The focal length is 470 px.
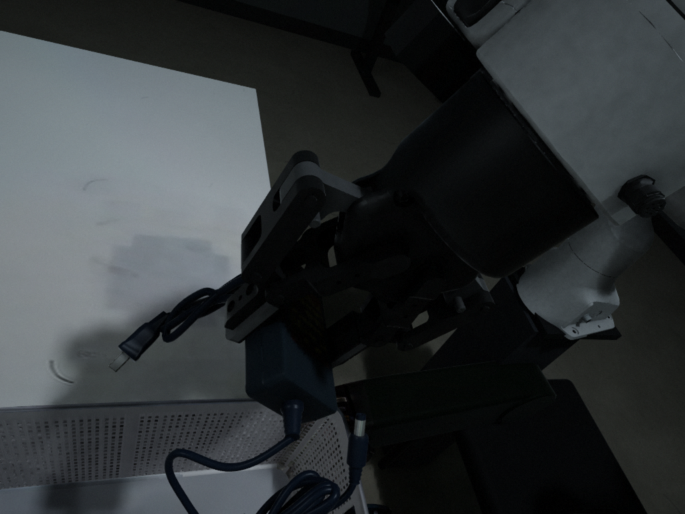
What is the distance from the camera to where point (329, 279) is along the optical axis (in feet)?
0.673

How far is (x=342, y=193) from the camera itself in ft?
0.614

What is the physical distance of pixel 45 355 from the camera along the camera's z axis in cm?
49.8

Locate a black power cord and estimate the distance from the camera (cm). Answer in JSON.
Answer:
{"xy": [271, 352], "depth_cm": 22.3}

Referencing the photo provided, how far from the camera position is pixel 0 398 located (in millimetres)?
455

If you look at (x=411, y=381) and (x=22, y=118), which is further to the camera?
(x=411, y=381)

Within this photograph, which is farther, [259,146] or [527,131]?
[259,146]

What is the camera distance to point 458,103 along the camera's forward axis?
0.579 ft

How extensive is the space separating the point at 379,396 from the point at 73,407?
0.585 m

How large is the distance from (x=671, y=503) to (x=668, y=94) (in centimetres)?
203.9

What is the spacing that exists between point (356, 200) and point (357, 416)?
0.117 meters

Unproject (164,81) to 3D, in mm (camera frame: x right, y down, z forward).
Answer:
(-356, -351, 938)

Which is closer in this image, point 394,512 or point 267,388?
point 267,388

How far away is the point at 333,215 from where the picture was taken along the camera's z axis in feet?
6.806

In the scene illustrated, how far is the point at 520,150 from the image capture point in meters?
0.158

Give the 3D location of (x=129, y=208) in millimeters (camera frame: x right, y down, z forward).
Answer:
(-308, -70, 678)

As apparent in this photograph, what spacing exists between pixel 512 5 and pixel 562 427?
44.59 inches

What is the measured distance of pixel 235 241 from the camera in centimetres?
70.6
